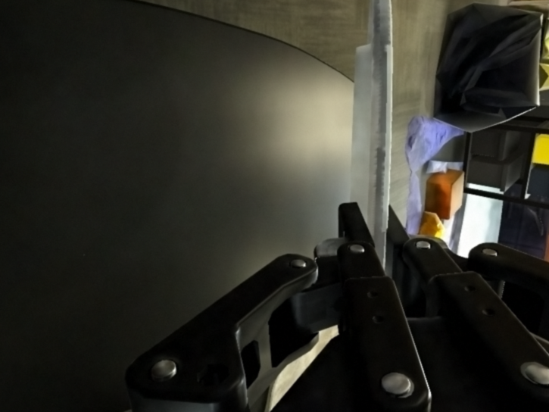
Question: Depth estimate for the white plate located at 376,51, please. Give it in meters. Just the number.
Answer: 0.149

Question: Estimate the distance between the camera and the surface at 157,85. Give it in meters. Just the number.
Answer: 0.275

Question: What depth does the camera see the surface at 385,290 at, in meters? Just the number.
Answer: 0.098

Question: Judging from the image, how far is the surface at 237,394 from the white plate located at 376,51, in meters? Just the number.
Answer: 0.121

